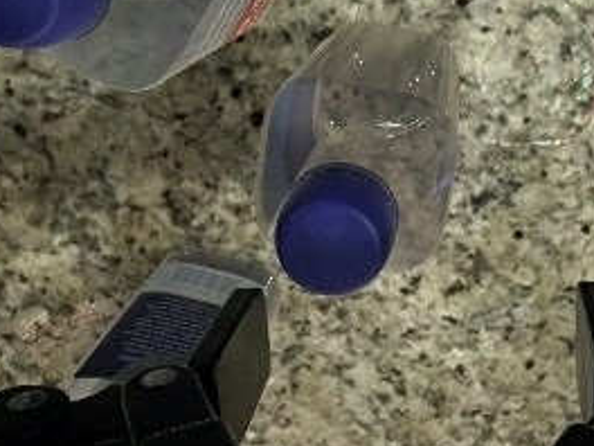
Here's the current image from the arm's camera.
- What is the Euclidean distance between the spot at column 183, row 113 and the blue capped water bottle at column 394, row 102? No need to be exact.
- ~7 inches
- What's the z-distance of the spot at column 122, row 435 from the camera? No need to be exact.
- ~5 inches
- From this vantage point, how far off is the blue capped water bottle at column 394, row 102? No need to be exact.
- ~9 inches
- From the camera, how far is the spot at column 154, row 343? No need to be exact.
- ~13 inches
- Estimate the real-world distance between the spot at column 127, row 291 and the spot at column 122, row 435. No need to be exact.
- ~12 inches
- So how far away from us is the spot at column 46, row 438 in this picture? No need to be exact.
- ~5 inches
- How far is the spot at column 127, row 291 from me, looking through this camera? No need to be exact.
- ~17 inches
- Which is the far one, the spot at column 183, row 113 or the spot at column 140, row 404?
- the spot at column 183, row 113
